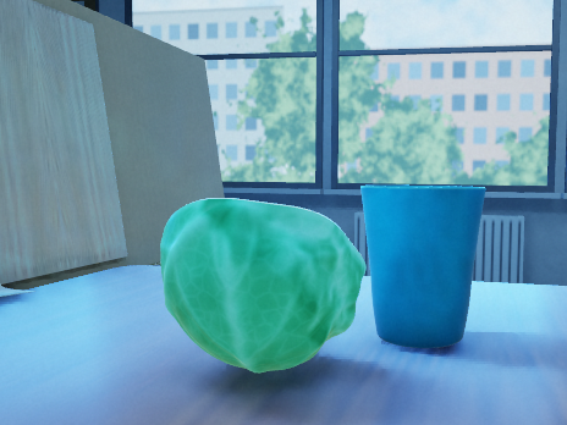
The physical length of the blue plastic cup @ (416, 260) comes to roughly 5.4 cm.
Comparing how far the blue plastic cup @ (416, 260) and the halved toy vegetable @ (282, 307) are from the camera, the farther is the blue plastic cup.
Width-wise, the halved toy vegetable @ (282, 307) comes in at 5.2 cm.
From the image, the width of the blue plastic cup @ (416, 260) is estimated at 3.5 cm.
